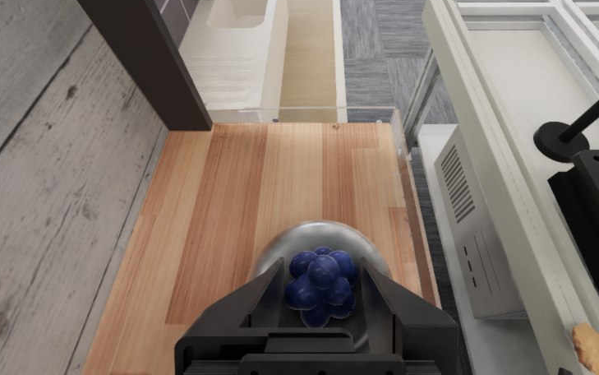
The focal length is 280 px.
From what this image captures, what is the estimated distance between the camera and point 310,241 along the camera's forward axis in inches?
7.64

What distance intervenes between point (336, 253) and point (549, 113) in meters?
0.405

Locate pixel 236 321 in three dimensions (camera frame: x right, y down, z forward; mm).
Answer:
(-22, 49, 107)

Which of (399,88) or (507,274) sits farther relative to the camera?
(399,88)

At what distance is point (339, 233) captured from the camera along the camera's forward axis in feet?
0.641

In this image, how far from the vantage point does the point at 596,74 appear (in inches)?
13.48

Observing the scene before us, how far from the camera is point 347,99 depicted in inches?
41.00

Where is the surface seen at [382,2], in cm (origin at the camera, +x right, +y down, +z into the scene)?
(44.1, -94.2, 135.4)

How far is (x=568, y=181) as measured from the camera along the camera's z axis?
0.792ft

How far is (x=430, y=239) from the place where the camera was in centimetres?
75.5

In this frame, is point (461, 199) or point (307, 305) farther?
point (461, 199)

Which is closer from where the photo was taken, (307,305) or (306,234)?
(307,305)

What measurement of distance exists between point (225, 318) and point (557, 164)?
410 mm

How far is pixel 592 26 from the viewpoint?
375mm

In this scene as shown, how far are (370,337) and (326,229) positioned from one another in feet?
0.241

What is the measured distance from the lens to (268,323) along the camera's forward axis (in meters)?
0.139

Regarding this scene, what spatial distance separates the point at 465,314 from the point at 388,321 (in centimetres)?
50.4
